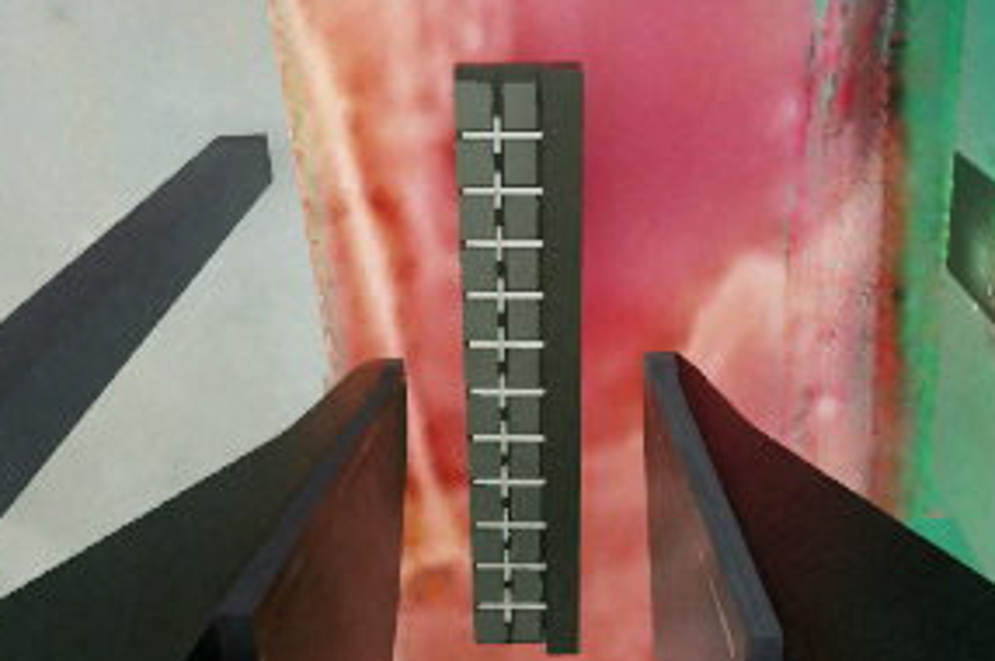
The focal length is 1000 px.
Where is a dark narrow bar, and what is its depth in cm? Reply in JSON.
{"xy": [523, 300], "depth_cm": 14.1}
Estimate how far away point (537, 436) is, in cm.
14.8
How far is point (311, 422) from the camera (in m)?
0.11
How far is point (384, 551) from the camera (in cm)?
11.8
